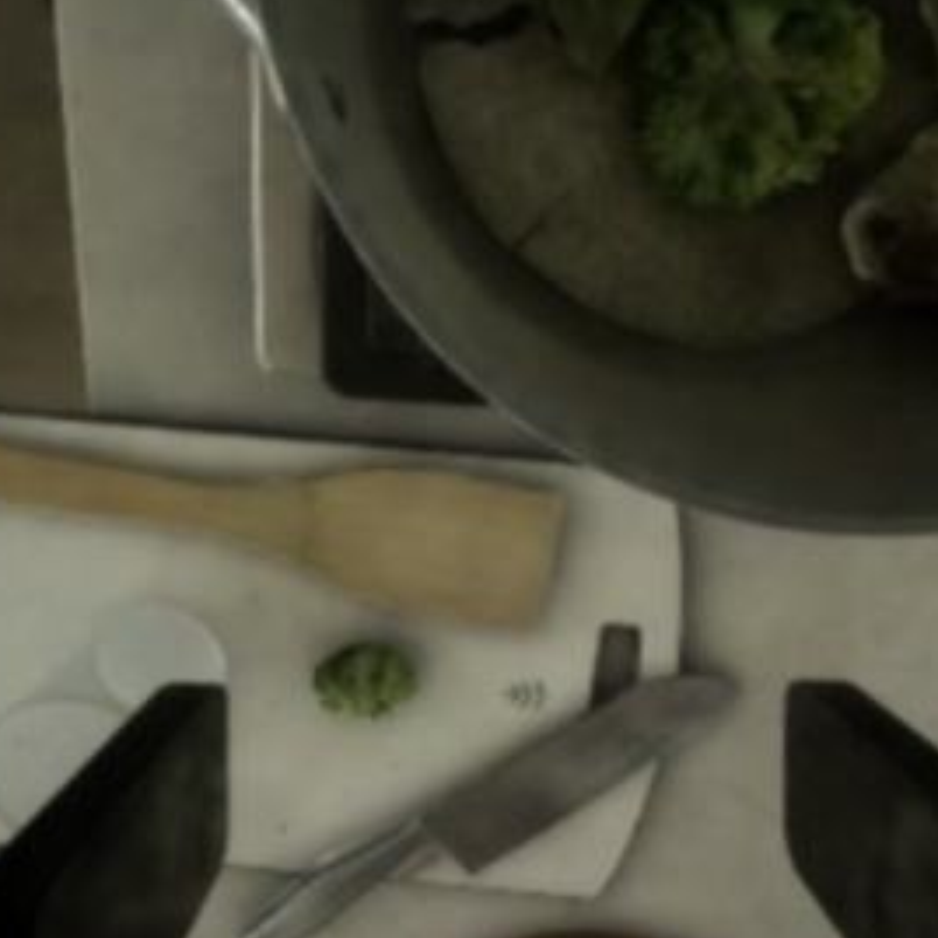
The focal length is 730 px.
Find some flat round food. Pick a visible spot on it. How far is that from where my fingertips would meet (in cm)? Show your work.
Where the fingertips would meet: at (504, 734), depth ≈ 9.2 cm
Flat round food: at (652, 250), depth ≈ 20.5 cm
Ahead = object depth - fingertip depth = 20.5 - 9.2 = 11.3 cm
Right of the fingertips ≈ 5.0 cm
Down from the fingertips ≈ -8.3 cm
Distance = sqrt(ahead^2 + right^2 + down^2) = sqrt(11.3^2 + 5.0^2 + (-8.3)^2) = 14.9 cm
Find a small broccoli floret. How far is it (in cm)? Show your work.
Location: (379, 673)
Edges: (326, 708), (405, 656)
Span in pixels = sqrt((405 - 326)^2 + (708 - 656)^2) = 95 px
True span ≈ 3.6 cm
Depth = focal length * true span / span in pixels = 730 * 3.6 / 95 = 27.7 cm
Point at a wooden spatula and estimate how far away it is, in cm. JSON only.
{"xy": [481, 568], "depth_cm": 28.4}
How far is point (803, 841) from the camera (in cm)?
8.1
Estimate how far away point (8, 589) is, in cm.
30.2
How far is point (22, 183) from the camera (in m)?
1.185
